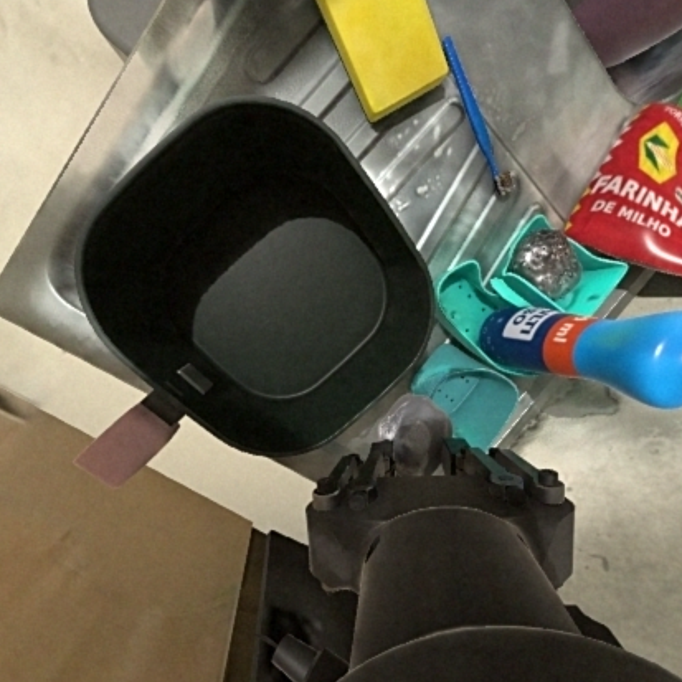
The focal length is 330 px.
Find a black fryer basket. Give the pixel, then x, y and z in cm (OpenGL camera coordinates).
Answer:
(203, 278), at (-13.0, 5.2, -35.9)

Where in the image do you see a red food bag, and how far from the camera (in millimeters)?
[651,185], 340 millimeters

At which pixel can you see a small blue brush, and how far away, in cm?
(478, 119), 36.5 cm

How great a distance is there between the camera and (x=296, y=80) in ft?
1.153

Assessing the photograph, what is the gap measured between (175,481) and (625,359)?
1.406 metres

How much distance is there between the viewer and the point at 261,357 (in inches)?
14.73

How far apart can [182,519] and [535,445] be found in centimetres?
116.0

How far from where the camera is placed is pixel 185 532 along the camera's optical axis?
104.3 cm

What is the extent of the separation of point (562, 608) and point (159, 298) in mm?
368

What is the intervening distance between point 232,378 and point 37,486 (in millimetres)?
925

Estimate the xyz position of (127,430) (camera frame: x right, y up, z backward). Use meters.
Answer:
(-0.145, -0.069, -0.238)

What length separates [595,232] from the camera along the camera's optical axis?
0.362 meters

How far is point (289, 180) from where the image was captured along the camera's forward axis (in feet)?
1.168

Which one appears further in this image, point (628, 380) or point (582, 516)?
point (582, 516)

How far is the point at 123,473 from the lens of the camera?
0.785 feet

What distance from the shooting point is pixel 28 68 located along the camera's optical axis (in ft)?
3.472

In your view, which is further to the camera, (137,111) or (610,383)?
(137,111)

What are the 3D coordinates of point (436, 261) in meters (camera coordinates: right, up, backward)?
(0.117, 0.081, -0.387)

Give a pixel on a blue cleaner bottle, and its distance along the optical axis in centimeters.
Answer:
(656, 352), 18.4 centimeters

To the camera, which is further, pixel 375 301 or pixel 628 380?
pixel 375 301

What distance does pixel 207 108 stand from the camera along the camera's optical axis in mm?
233
